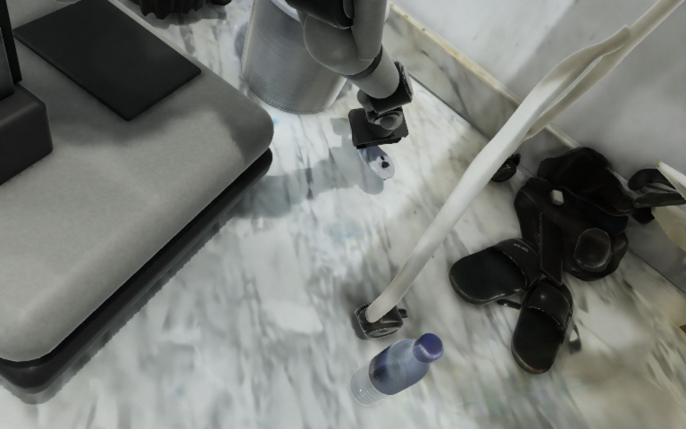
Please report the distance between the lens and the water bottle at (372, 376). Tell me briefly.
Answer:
27.7 inches or so.
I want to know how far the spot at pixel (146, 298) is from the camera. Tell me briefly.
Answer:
Estimated at 29.2 inches.
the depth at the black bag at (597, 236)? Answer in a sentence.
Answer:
Its depth is about 42.0 inches.
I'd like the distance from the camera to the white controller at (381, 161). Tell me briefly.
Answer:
Somewhere near 37.6 inches.
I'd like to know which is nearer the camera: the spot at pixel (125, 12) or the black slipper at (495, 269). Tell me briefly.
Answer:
The spot at pixel (125, 12).
